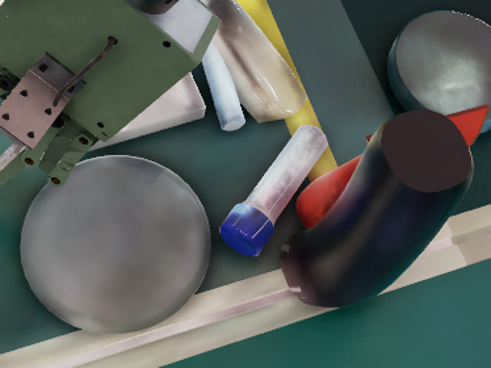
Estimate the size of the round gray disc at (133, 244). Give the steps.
Physical span ≈ 12.9 cm
Edges: (21, 244), (211, 244)
Span in the image = 211 - 21 = 190 px
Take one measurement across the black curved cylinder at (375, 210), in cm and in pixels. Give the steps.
Physical span ≈ 6.2 cm
Edges: (346, 186), (423, 250)
Span in the image = √((423 - 346)² + (250 - 186)²) = 100 px
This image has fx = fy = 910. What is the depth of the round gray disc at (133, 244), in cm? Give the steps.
Depth = focal length · physical span / span in the image = 910 · 12.9 / 190 = 61.8 cm
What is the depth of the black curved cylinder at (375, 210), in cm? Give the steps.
Depth = focal length · physical span / span in the image = 910 · 6.2 / 100 = 56.4 cm
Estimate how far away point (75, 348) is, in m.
0.602
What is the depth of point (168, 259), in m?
0.621
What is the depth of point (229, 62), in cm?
71.5
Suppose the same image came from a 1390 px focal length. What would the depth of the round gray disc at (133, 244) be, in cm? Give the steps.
Depth = focal length · physical span / span in the image = 1390 · 12.9 / 190 = 94.4 cm
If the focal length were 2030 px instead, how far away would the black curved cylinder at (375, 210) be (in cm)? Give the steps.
Depth = focal length · physical span / span in the image = 2030 · 6.2 / 100 = 125.9 cm
